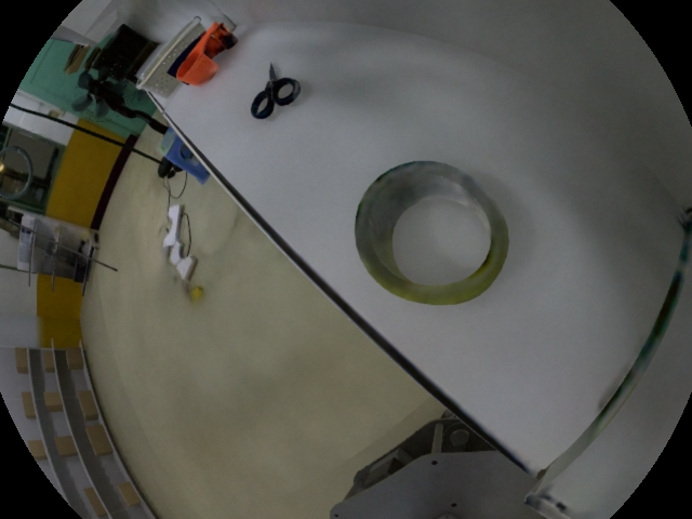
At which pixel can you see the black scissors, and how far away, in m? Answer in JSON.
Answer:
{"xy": [276, 88], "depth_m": 0.260}

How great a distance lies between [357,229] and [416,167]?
5.6cm

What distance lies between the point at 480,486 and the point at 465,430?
179 millimetres

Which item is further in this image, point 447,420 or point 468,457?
point 447,420

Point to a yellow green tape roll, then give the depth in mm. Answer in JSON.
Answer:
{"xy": [378, 238], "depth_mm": 167}

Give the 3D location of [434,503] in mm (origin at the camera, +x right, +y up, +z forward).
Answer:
(194, -536, 353)

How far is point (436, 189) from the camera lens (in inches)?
6.61

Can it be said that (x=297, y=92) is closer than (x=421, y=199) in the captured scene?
No

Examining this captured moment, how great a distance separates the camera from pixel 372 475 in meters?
0.51

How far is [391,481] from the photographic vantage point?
40.0 centimetres

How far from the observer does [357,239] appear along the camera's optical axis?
156 mm

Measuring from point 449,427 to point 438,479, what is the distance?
177mm

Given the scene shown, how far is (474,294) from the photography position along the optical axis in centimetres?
12.8

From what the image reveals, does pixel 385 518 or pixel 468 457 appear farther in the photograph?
pixel 385 518

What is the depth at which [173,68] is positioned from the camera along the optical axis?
0.36 m

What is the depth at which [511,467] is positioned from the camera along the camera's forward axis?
314 mm

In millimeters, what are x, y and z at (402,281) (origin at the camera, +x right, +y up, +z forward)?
(32, -13, 143)

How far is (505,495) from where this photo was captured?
297 millimetres

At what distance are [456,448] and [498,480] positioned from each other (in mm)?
192
